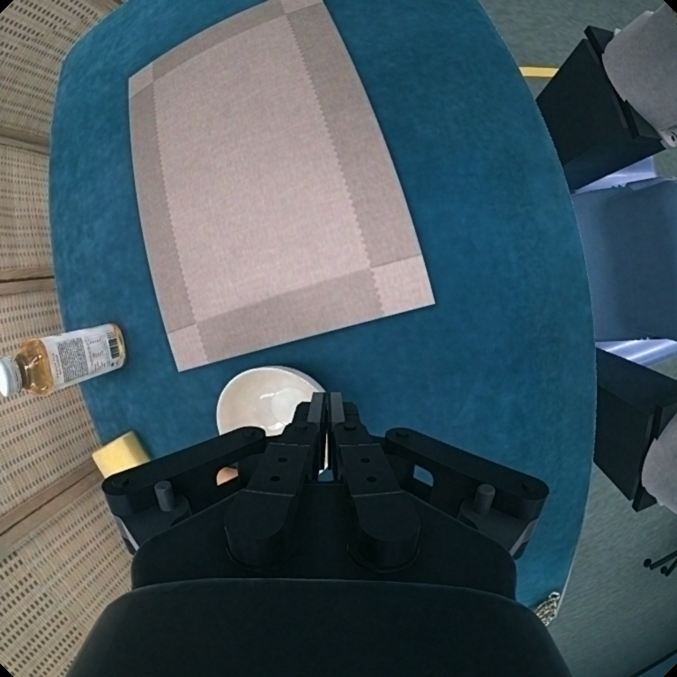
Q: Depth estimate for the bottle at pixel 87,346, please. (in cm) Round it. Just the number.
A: 30
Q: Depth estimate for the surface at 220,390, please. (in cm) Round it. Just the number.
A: 35
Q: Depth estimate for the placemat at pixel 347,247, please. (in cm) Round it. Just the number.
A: 30
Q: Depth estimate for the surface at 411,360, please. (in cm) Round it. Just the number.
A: 31
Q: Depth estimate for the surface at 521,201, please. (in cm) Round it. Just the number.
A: 26
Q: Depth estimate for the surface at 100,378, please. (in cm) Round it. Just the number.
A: 39
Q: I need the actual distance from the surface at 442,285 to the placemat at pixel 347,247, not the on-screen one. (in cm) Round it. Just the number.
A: 10
